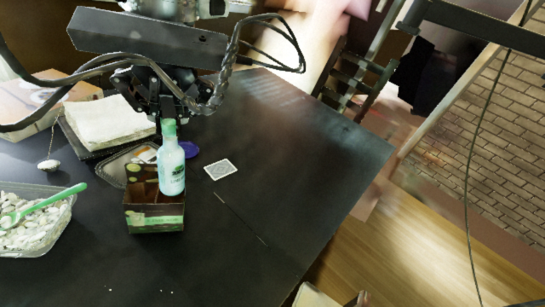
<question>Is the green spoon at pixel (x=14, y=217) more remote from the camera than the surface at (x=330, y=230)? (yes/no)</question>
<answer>no</answer>
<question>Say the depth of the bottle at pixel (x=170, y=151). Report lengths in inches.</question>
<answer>15.4</answer>
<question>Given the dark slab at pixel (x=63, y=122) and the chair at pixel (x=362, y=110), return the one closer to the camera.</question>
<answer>dark slab</answer>
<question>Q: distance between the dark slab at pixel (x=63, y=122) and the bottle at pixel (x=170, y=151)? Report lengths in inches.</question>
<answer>19.4</answer>
